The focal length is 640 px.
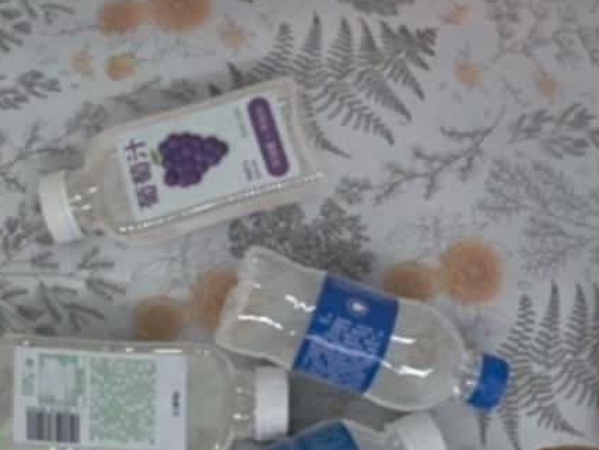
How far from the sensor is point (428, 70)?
0.405m

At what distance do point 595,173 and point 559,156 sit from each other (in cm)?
2.9

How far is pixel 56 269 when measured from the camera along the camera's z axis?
362 millimetres

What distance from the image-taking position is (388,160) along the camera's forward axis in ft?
1.281

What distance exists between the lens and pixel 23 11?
0.393m

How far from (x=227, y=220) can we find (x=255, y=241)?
21 mm

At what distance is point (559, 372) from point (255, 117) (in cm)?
24.1

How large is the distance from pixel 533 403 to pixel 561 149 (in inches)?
6.50

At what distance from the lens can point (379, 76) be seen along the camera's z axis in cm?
40.1

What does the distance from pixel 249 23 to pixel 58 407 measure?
0.858 ft

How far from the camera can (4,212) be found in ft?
1.202

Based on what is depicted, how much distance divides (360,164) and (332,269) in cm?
6.7

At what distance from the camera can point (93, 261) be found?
0.365 metres

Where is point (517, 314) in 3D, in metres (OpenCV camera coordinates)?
(0.133, 0.056, 0.377)

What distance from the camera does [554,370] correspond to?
37.2 centimetres

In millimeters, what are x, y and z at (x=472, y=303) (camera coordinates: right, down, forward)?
(104, 48, 377)

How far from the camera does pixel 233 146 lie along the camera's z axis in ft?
1.127

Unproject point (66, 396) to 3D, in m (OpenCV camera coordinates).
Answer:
(-0.120, 0.090, 0.311)
